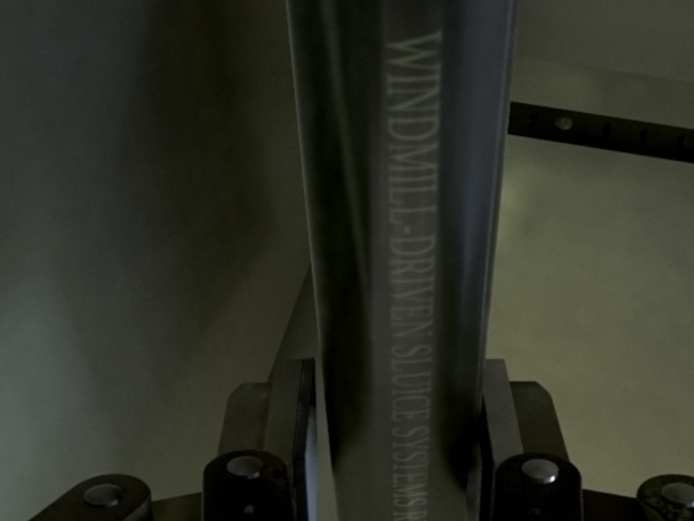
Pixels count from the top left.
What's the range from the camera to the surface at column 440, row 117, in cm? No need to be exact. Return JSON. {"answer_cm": 13}
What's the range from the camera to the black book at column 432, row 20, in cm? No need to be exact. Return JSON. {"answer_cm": 12}
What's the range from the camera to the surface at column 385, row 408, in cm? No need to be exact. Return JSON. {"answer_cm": 17}
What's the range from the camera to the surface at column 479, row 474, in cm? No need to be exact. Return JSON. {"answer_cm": 18}
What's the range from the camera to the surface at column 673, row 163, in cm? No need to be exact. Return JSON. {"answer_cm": 45}
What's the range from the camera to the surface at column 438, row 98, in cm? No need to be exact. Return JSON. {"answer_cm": 13}
